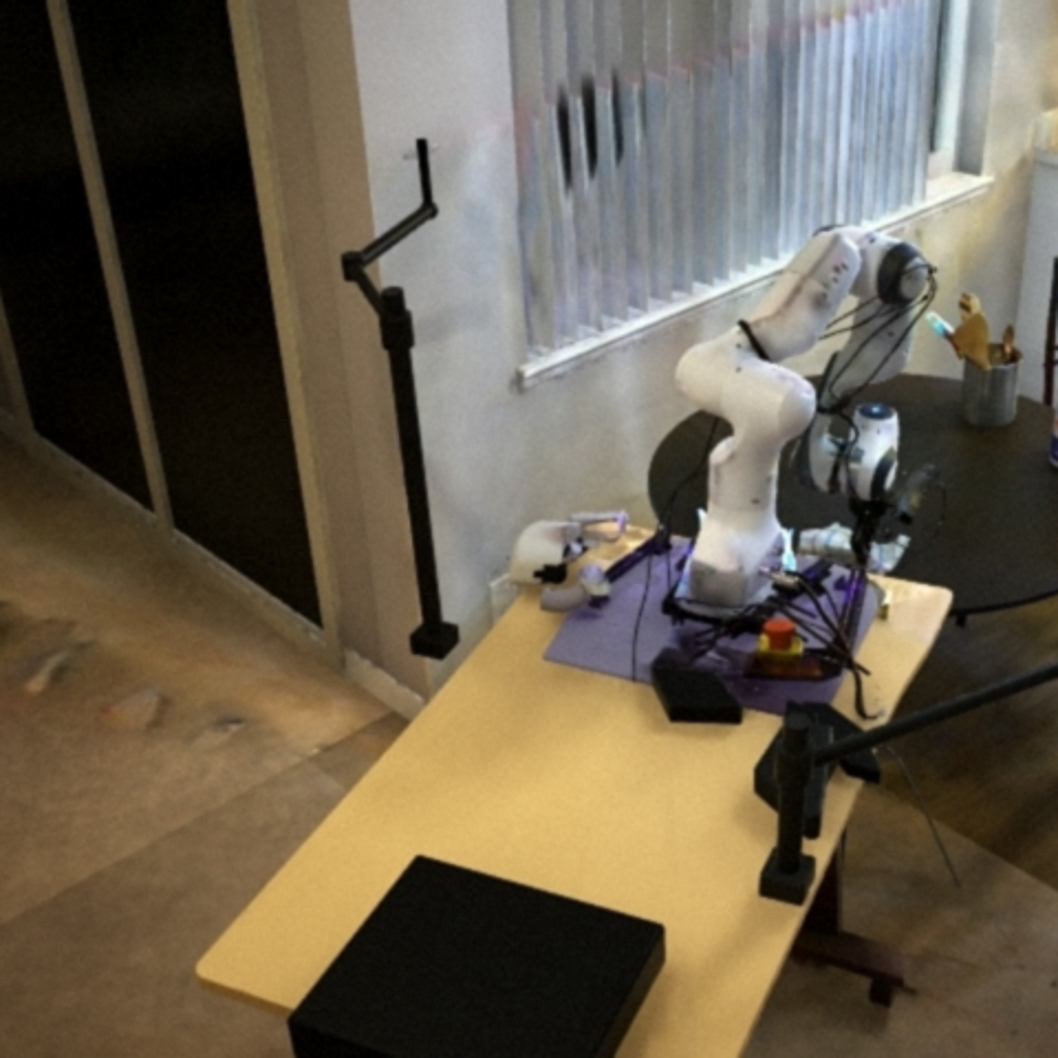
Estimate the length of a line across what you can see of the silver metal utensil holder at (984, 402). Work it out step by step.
True size ≈ 20.0 cm
Opposite edges: (984, 427), (995, 344)
Size in pixels = √((995 - 984)² + (427 - 344)²) = 84 px
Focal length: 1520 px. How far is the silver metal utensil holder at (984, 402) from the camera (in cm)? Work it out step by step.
Depth = focal length · true size / size in pixels = 1520 · 20.0 / 84 = 361.9 cm
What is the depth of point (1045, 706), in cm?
380.6
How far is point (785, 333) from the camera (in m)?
2.393
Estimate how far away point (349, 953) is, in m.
1.823
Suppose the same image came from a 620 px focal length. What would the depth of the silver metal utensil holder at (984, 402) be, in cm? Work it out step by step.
Depth = focal length · true size / size in pixels = 620 · 20.0 / 84 = 147.6 cm
